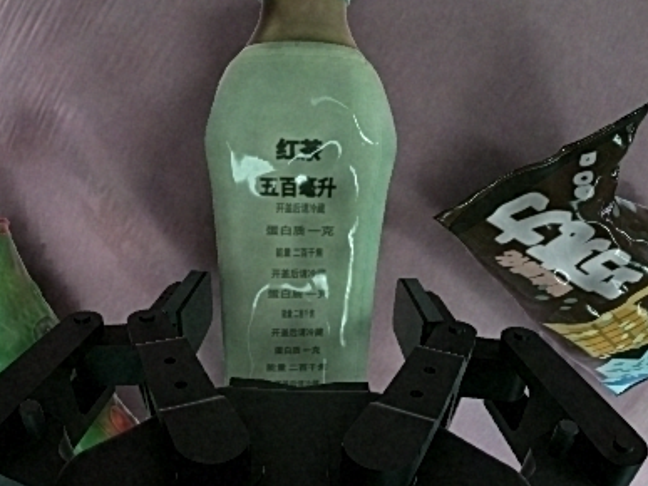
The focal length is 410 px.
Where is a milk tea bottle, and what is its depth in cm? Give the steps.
Pixel: (282, 320)
Endpoints: (212, 194), (389, 180)
Apparent span = sqrt((389 - 212)^2 + (194 - 180)^2) = 178 px
Physical span: about 5.1 cm
Depth = focal length * physical span / apparent span = 410 * 5.1 / 178 = 11.7 cm
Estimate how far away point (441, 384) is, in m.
0.072
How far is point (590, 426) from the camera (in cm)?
5.8
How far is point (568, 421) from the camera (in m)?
0.061
